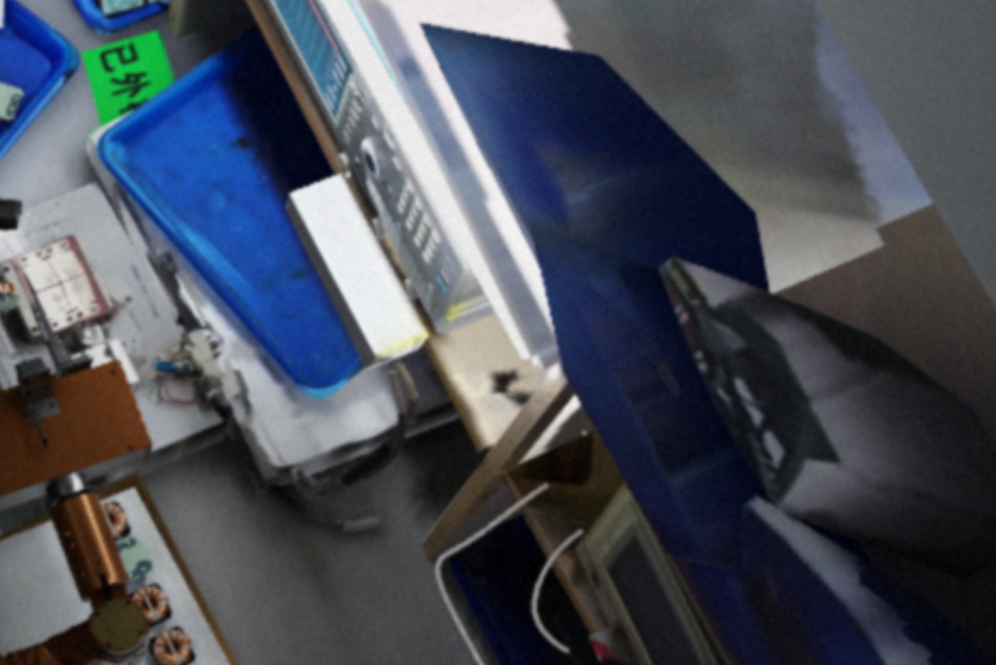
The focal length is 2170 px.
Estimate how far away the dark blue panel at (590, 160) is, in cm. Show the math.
Real span ≈ 14.6 cm
Edge pixels: (519, 231), (647, 104)
Span in pixels = sqrt((647 - 519)^2 + (231 - 104)^2) = 180 px
Distance = focal length * real span / span in pixels = 2170 * 14.6 / 180 = 176.0 cm
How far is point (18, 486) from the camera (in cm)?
181.2
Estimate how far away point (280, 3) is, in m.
1.903
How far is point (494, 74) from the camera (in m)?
1.671
